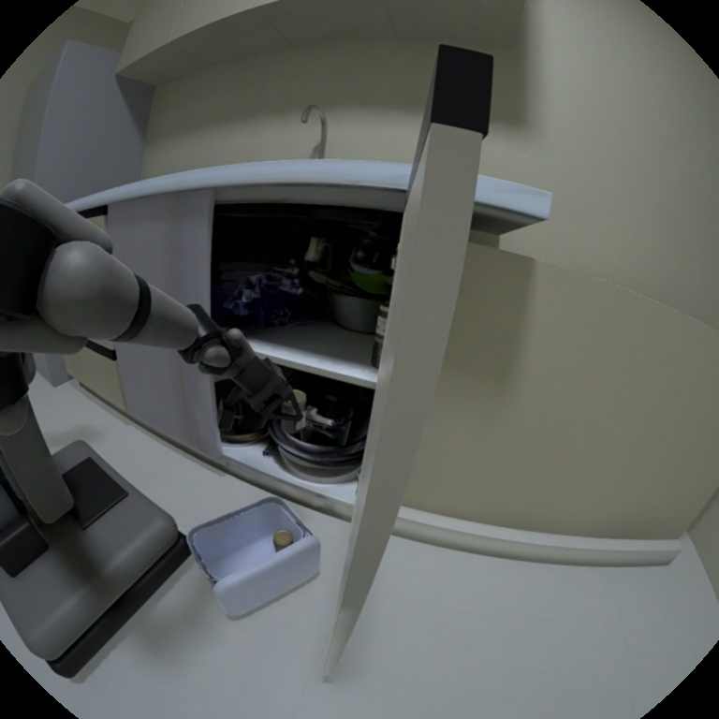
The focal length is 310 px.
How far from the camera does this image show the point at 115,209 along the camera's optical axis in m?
0.659

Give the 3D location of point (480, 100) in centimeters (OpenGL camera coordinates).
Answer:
(4.1, 8.8, -7.6)

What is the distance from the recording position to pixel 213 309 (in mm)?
762

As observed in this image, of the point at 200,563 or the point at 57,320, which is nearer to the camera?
the point at 57,320

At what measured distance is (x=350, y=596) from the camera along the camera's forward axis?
7.46 inches

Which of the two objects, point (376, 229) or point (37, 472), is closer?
point (37, 472)

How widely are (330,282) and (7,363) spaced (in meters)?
0.816

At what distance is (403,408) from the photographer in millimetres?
122

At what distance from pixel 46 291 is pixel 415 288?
223 millimetres

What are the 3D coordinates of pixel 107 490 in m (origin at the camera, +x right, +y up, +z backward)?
(-0.577, -0.299, -0.512)

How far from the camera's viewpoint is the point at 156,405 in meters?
0.857

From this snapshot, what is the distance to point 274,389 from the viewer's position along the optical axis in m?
0.478

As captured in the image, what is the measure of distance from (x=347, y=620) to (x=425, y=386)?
24.2 centimetres

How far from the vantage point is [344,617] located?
20.9 cm

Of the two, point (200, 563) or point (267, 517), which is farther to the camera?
point (267, 517)

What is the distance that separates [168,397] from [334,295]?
0.588 metres

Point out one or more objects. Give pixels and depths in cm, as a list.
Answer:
- green bowl [371, 286]: 80.4 cm
- beige cabinet door [413, 330]: 11.0 cm
- white box [244, 555]: 64.8 cm

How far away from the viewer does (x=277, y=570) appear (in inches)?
19.96
